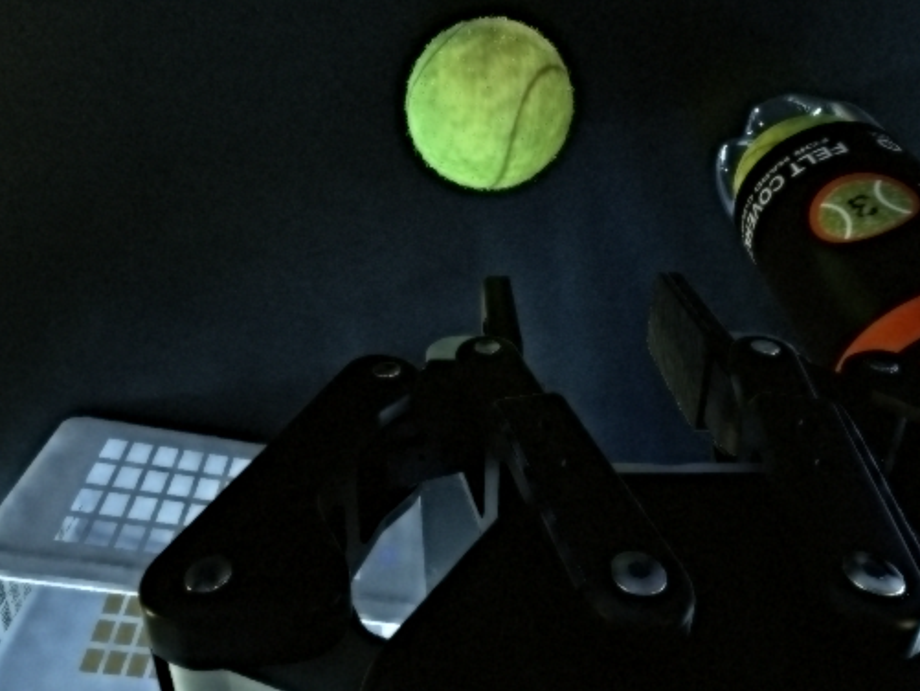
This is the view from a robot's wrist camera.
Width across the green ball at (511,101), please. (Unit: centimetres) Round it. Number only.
6
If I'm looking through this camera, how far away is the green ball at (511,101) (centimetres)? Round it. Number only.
25
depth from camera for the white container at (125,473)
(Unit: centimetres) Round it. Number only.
49
